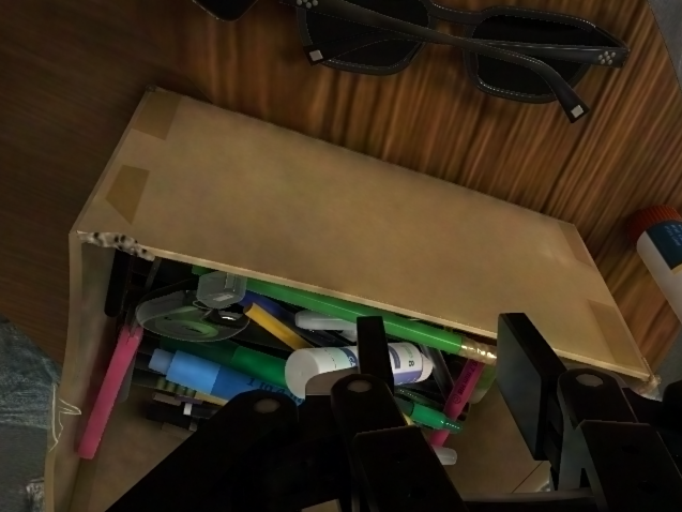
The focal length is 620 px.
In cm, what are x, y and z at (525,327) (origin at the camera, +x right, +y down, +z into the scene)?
(4.7, 1.8, 15.7)

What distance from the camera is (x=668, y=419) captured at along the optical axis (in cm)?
12.1

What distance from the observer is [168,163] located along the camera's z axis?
0.239m

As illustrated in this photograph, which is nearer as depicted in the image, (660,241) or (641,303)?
(660,241)

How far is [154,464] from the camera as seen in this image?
35.9cm

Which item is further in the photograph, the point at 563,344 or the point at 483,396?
the point at 483,396

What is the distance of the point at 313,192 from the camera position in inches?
10.26

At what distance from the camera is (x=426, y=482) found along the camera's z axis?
89 millimetres

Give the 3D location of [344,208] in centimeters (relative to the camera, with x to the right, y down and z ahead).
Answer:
(0.1, -2.0, 26.0)

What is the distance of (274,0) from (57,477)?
244 millimetres

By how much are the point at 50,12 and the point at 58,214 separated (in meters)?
0.107

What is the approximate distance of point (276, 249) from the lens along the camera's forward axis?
224 mm

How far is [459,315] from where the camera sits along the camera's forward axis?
0.774 feet

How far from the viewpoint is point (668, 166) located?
315 mm

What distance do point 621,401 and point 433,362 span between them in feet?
0.736

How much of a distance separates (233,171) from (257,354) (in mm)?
111

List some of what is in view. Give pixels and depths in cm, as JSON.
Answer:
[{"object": "black sunglasses", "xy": [533, 66], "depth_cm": 24.1}, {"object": "yellow pencil", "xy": [266, 321], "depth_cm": 28.9}]

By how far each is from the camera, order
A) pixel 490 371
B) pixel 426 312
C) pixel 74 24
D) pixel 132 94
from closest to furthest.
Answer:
pixel 426 312 → pixel 74 24 → pixel 132 94 → pixel 490 371
